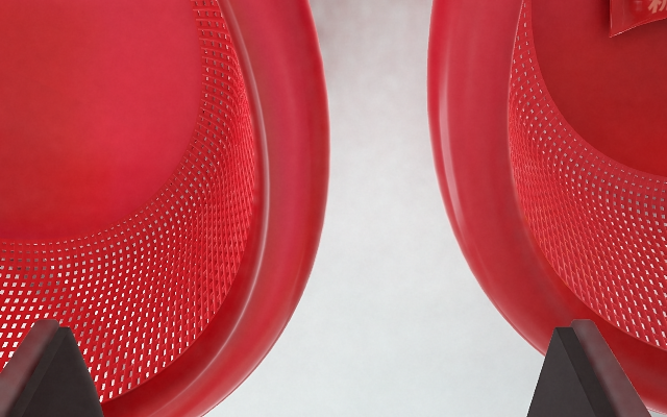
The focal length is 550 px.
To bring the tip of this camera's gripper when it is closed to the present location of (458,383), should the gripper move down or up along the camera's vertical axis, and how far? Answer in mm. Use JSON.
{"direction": "down", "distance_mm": 98}

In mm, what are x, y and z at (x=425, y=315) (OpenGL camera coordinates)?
(63, -72, -375)

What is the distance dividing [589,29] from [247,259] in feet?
0.630

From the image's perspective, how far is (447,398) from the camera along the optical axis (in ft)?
1.393

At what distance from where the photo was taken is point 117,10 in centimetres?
25.5

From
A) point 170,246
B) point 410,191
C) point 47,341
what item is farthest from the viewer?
point 410,191

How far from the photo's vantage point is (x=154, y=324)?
0.866 feet

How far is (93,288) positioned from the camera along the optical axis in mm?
312

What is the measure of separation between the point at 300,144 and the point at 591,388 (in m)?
0.102

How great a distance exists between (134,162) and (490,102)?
20.8 cm

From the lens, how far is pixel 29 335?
9.8 cm

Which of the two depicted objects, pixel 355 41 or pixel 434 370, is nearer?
pixel 355 41

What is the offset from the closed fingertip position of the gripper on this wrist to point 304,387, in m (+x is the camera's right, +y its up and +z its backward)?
(-0.018, -0.102, -0.308)

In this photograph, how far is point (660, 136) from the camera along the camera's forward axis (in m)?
0.290

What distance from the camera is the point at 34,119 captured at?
28.4 centimetres

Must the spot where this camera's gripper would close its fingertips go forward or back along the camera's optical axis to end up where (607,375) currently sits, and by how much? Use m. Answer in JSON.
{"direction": "back", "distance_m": 0.019}

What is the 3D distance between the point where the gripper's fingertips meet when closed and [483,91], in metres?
0.090

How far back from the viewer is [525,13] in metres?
0.254

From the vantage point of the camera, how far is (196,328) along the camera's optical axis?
0.234 m

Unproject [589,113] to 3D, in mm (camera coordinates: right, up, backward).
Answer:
(131, 49, -283)

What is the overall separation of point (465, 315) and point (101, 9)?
282 millimetres

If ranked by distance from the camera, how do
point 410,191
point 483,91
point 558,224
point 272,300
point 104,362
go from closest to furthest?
point 483,91 < point 272,300 < point 558,224 < point 104,362 < point 410,191

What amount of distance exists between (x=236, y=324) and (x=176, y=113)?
0.129m

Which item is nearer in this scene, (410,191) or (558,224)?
(558,224)

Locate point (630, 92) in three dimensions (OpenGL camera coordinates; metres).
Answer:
(0.148, 0.058, -0.276)

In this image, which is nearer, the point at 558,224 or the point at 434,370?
the point at 558,224

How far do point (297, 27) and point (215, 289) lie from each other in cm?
12.5
